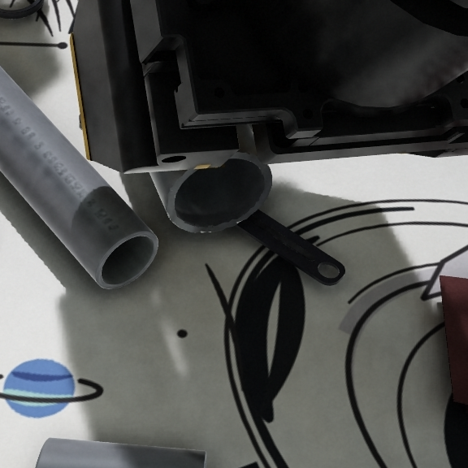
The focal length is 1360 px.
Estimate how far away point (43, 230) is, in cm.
41.3
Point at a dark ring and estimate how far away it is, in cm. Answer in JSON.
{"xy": [18, 15], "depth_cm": 47.0}
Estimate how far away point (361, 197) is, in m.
0.43
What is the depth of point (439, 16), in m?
0.26
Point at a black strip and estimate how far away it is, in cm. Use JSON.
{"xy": [289, 249], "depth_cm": 40.8}
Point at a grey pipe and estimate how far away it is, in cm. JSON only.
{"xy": [56, 184], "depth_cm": 39.6}
